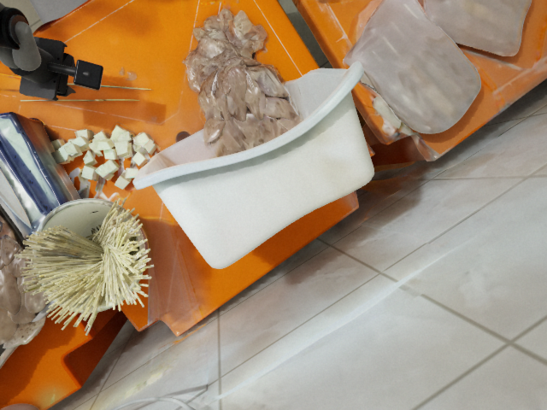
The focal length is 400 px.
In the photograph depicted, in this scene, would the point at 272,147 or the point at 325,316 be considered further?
the point at 325,316

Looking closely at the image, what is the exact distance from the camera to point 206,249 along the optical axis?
1.844 ft

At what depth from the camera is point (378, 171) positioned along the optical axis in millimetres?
1490

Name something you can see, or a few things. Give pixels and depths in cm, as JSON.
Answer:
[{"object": "white plastic tub", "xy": [290, 188], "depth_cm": 57.0}]

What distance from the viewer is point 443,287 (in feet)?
1.730

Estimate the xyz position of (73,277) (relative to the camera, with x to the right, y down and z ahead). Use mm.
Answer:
(-357, 129, 720)

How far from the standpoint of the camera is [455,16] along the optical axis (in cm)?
93.2

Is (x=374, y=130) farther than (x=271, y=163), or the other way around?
(x=374, y=130)

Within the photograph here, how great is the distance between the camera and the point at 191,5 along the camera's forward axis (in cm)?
89.3

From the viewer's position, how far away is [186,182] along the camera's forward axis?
534 millimetres

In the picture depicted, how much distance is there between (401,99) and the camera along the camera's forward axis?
0.896m

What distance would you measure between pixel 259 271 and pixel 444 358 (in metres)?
0.580

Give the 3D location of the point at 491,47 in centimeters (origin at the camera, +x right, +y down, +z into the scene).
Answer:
(52.1, -37.7, 96.1)

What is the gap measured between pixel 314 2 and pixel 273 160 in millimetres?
564

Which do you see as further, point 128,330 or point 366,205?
point 128,330

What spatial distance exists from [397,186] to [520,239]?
606 millimetres

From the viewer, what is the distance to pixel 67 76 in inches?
28.46

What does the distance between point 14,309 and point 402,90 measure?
91.1 cm
